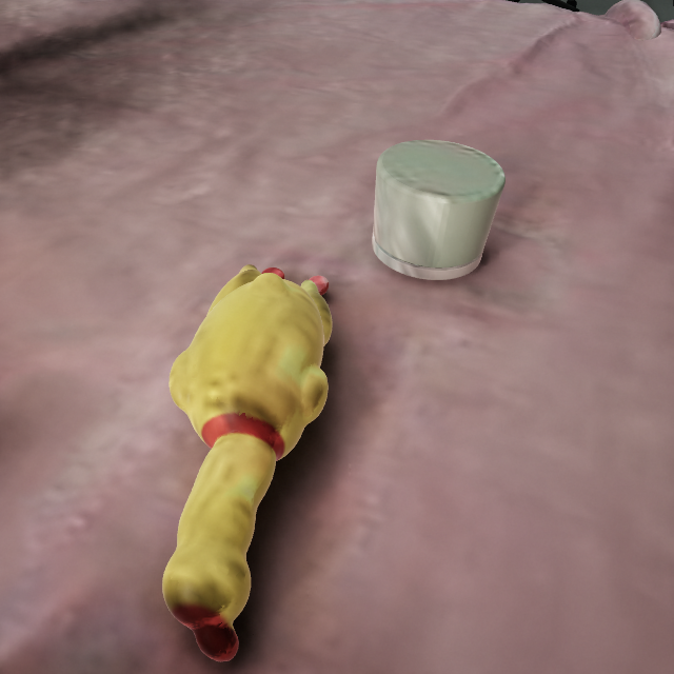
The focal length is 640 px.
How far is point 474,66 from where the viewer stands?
492 mm

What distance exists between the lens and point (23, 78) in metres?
0.417

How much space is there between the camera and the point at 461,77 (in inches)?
18.53

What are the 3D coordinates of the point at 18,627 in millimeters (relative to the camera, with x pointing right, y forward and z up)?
(-78, 158, -71)

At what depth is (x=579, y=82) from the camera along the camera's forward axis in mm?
475

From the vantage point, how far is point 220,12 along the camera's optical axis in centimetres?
55.1

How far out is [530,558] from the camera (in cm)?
18.1

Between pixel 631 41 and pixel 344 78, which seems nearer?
pixel 344 78

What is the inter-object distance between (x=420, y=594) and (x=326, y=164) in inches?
9.67

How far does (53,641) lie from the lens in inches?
6.16

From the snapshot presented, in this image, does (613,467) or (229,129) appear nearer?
(613,467)

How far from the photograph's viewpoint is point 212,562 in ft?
0.486

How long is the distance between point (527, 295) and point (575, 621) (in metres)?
0.143

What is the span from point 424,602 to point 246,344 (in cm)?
8.5

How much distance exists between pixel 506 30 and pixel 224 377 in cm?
51.5

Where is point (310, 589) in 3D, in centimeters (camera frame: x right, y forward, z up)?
(-0.7, 17.1, -6.7)

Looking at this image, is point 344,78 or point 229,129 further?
point 344,78
